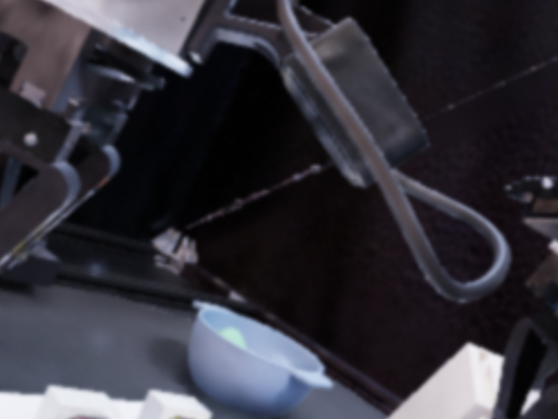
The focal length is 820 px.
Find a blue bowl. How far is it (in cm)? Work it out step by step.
Location: (270, 384)
Opposite edges: (190, 337), (306, 395)
Span in pixels = sqrt((306 - 190)^2 + (395 - 337)^2) = 130 px
Actual span: about 10.9 cm
Depth = focal length * actual span / span in pixels = 820 * 10.9 / 130 = 68.8 cm
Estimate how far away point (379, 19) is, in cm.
102.0
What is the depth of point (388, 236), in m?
0.957
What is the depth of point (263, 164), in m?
1.083
